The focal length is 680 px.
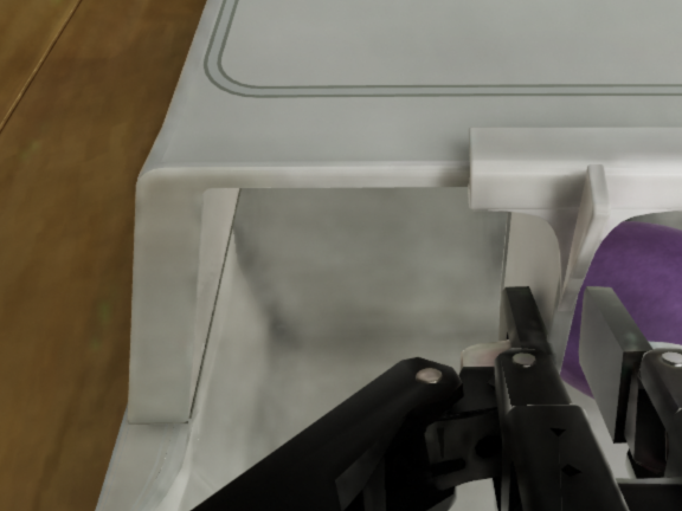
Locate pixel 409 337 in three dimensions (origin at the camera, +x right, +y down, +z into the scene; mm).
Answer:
(30, 35, 289)

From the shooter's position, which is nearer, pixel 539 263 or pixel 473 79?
pixel 473 79

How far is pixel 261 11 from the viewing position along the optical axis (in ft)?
0.486

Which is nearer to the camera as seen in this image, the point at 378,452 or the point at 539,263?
the point at 378,452

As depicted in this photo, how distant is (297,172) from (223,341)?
0.137 metres

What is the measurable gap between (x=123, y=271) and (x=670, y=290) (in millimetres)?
427

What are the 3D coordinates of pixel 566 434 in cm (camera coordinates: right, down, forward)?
(3.2, 2.5, 9.2)

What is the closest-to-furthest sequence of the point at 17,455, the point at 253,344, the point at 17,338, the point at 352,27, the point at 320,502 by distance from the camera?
1. the point at 320,502
2. the point at 352,27
3. the point at 253,344
4. the point at 17,455
5. the point at 17,338

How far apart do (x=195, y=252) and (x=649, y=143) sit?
0.271 ft

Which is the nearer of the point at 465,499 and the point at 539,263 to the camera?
the point at 539,263

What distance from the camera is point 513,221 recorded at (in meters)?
0.210

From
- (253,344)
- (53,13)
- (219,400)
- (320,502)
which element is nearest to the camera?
(320,502)

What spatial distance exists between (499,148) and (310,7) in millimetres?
63

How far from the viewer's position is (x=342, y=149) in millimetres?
116

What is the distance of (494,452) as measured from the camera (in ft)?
0.405

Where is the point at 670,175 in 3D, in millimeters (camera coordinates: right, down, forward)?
(51, -12, 100)

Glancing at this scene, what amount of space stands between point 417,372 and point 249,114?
0.056 meters

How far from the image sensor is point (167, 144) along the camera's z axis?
0.400 feet

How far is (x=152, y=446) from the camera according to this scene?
179 mm

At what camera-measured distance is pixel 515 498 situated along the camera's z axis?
101 mm

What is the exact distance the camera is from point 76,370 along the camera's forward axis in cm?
47.6

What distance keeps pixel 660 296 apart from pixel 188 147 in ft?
0.459

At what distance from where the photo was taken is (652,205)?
0.105 metres
